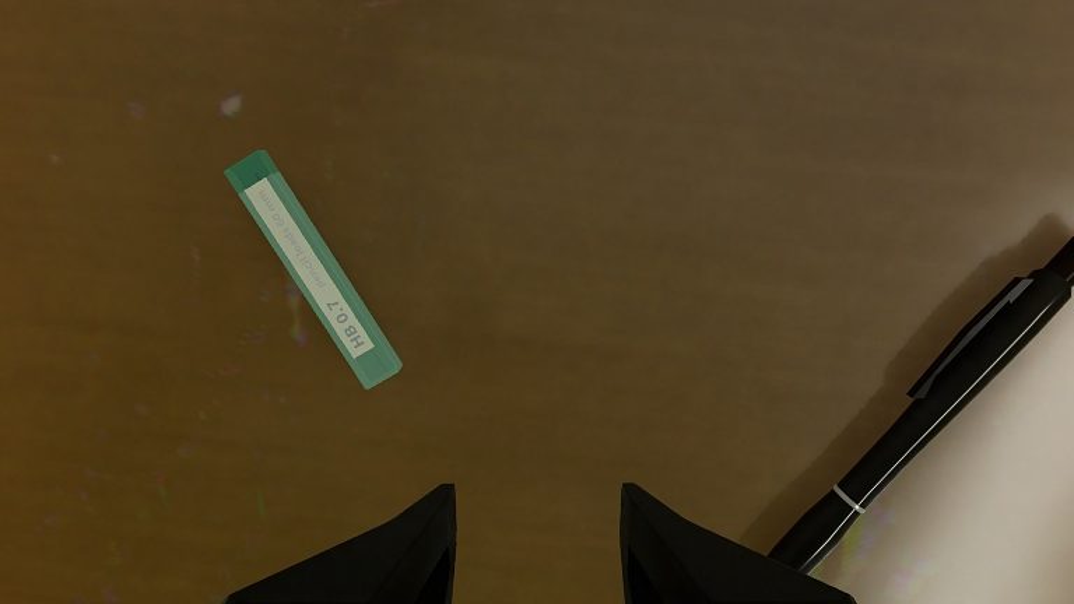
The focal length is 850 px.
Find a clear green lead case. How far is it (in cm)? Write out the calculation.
Pixel: (357, 337)
Opposite edges: (243, 159), (385, 379)
Size in pixels = sqrt((385 - 243)^2 + (379 - 159)^2) = 262 px
True size ≈ 6.5 cm
Depth = focal length * true size / size in pixels = 850 * 6.5 / 262 = 21.1 cm
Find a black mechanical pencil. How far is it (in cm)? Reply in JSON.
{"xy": [954, 372], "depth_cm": 21.5}
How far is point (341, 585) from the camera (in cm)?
11.0
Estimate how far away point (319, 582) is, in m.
0.111
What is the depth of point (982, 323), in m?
0.214
